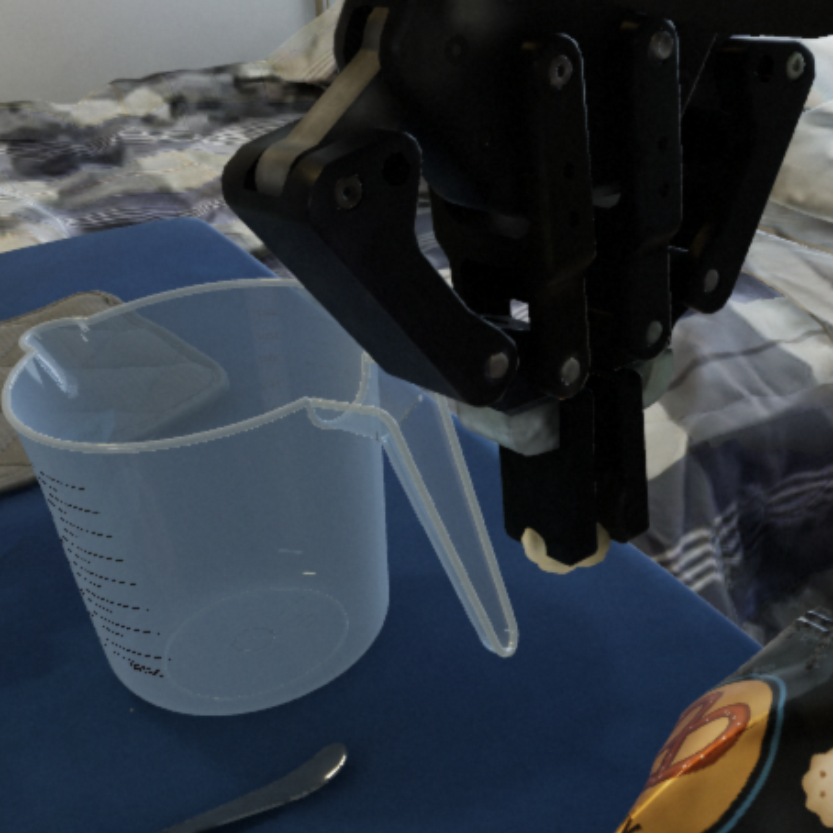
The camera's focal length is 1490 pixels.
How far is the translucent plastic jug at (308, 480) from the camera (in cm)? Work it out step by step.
Real size ~ 13.4 cm
Opposite edges: (62, 542), (458, 443)
Size in pixels = sqrt((458 - 62)**2 + (542 - 443)**2) = 408 px
Distance = focal length * real size / size in pixels = 1490 * 13.4 / 408 = 48.9 cm
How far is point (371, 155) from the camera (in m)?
0.237
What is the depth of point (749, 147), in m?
0.302
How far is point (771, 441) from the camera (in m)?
1.243
